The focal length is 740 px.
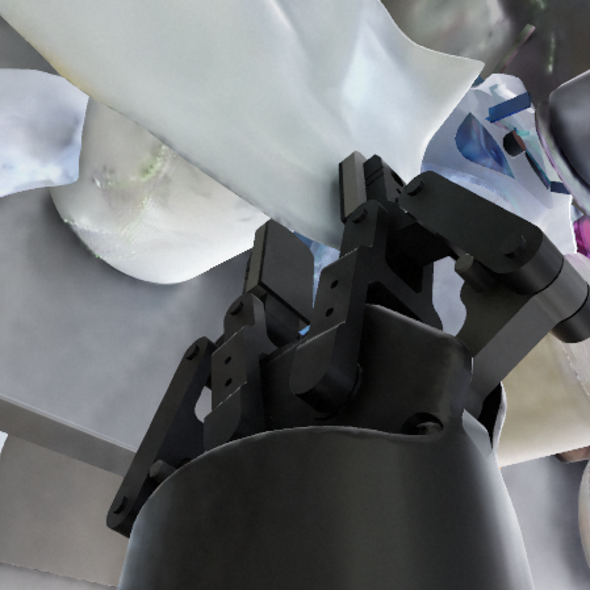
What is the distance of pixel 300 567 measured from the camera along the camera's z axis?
10.3 cm

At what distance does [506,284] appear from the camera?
0.143 meters

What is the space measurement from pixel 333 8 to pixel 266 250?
0.102 meters

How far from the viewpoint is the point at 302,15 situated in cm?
26.5

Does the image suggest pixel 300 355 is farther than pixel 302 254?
No

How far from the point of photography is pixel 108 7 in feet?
0.696

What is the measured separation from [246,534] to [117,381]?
317mm

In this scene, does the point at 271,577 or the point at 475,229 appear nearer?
the point at 271,577

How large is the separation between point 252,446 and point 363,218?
8.8 cm

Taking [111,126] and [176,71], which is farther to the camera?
[111,126]

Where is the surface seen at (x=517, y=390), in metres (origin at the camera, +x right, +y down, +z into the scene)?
(0.156, 0.067, 0.517)

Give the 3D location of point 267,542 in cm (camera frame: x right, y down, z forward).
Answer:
(-0.4, 3.5, 10.7)

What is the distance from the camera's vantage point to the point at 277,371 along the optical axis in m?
0.180

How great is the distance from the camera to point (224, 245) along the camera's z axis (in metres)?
0.416

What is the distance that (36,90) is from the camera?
384 mm

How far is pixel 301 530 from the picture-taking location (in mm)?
108

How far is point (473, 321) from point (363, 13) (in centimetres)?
17.6
